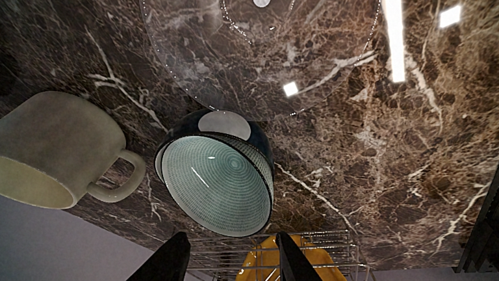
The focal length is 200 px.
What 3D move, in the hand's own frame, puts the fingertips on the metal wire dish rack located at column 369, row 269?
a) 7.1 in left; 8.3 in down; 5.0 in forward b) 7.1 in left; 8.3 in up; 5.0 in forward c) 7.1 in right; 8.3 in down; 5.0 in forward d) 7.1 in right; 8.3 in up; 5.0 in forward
c
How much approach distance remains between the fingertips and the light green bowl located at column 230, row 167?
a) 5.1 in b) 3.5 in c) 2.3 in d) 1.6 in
a
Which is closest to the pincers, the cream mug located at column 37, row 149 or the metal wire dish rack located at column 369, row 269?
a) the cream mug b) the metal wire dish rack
a
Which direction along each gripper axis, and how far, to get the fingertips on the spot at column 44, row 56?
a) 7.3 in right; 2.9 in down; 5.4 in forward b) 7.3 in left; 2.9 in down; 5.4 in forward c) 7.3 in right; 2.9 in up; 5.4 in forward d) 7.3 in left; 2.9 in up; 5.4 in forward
d
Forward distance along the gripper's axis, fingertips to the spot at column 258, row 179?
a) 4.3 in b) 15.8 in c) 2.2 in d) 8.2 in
a
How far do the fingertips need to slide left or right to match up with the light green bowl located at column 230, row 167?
0.6 in left
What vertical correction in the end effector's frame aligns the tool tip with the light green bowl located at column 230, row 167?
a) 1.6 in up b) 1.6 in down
b
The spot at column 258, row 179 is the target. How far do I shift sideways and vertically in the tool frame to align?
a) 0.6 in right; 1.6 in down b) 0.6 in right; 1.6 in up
a
